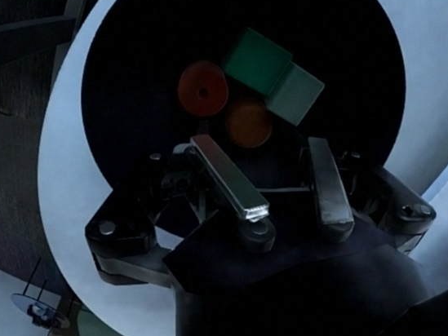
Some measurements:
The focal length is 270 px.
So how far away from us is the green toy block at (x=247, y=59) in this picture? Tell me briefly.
Close to 14.6 cm.

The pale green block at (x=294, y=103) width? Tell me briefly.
About 2.4 cm, judging by the image.

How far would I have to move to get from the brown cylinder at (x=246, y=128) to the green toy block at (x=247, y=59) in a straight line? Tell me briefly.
It's about 4.4 cm.

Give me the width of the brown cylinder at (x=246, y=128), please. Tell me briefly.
Best guess: 3.0 cm.

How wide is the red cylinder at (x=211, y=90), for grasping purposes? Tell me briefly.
roughly 2.9 cm

